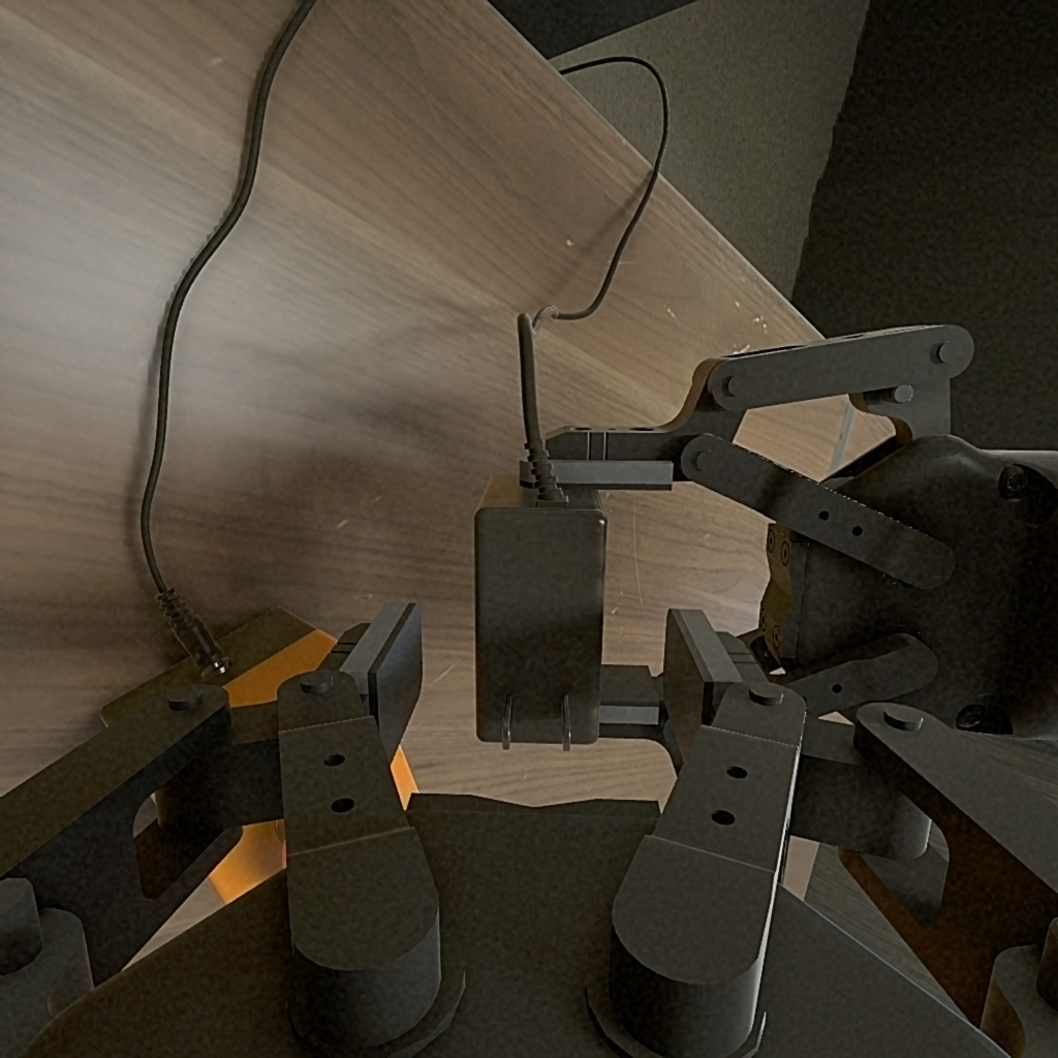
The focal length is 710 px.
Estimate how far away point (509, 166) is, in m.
0.317
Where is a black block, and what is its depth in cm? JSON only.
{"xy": [561, 664], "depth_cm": 16.0}
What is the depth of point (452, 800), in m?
0.088
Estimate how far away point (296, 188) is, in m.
0.255
